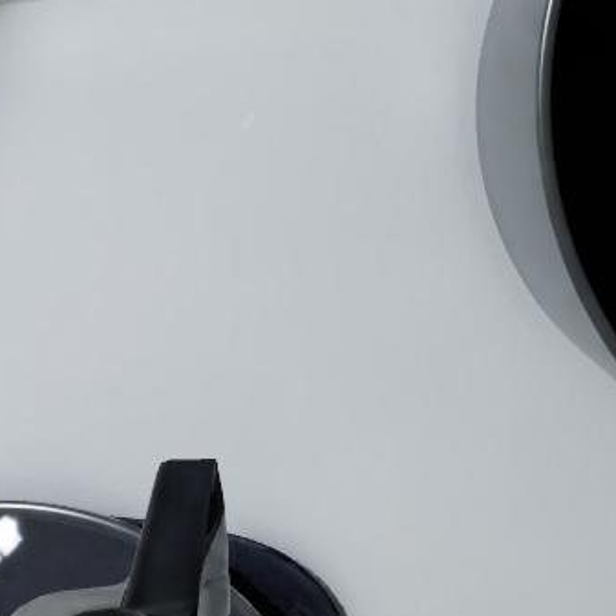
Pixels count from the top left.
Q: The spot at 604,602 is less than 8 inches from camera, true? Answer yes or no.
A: No
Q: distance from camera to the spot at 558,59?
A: About 15.1 inches
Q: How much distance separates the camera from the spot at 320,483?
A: About 16.1 inches
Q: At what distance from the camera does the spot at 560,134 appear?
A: About 15.2 inches
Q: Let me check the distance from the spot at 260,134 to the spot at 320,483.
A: About 4.2 inches
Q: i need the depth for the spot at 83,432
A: About 15.9 inches
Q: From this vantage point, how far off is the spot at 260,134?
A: About 15.5 inches
